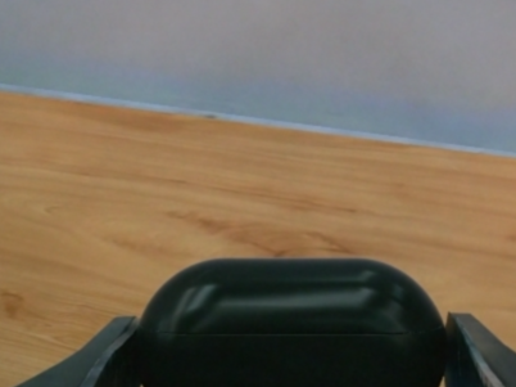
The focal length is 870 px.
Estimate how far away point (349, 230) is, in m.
0.549
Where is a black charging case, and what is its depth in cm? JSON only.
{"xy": [325, 352], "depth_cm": 18.0}
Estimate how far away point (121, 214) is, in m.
0.578
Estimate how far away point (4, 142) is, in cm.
67.1
